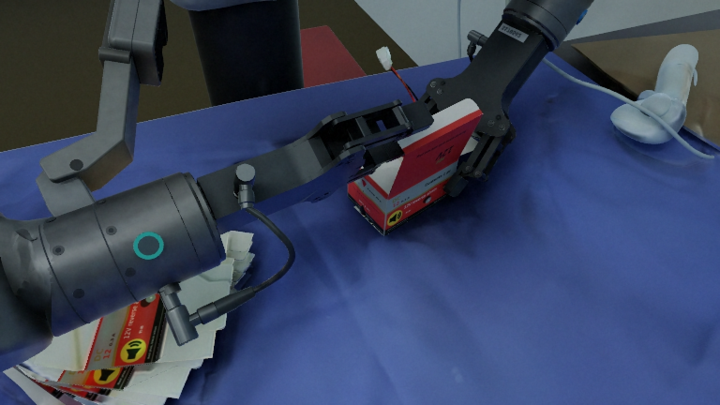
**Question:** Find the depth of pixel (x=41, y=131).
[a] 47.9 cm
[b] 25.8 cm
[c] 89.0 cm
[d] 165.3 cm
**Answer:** d

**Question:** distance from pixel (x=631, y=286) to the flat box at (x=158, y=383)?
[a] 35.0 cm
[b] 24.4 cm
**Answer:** a

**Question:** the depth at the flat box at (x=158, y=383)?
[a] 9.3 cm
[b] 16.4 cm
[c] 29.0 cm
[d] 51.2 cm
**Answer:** c

